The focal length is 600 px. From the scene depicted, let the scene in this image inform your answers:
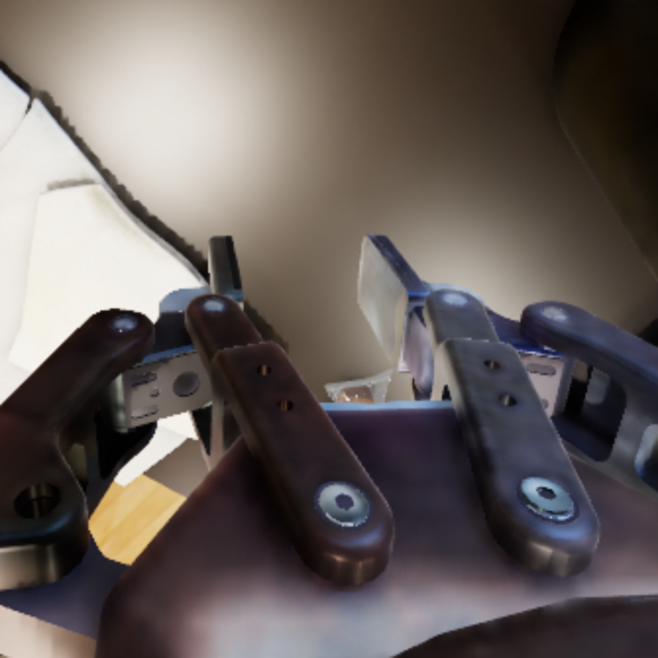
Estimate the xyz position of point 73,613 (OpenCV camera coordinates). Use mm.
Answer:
(-31, 33, 75)

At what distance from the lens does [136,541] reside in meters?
1.802

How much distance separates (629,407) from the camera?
123 mm

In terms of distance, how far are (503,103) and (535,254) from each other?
111 mm

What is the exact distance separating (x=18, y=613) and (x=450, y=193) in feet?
1.190

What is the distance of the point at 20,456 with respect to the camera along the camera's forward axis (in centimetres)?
8.3

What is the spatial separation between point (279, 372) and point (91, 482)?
39mm

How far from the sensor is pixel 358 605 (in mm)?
76

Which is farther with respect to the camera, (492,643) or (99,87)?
(99,87)

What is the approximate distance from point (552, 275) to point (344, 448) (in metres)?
0.389

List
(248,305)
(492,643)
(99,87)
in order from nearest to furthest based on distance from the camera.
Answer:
(492,643) < (99,87) < (248,305)

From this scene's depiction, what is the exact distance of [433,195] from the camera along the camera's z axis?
1.298 ft

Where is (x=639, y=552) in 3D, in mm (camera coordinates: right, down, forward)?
(36, 25, 88)

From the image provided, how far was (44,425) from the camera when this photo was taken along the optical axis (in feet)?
0.290

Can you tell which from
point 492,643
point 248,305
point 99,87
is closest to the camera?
point 492,643

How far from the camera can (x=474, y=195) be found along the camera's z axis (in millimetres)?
399

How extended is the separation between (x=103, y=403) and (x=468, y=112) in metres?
0.313

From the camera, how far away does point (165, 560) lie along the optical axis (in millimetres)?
76

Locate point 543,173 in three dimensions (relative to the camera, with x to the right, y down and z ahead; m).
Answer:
(0.131, -0.101, 0.395)

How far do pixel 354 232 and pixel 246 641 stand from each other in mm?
351

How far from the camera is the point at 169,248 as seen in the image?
15.23 inches
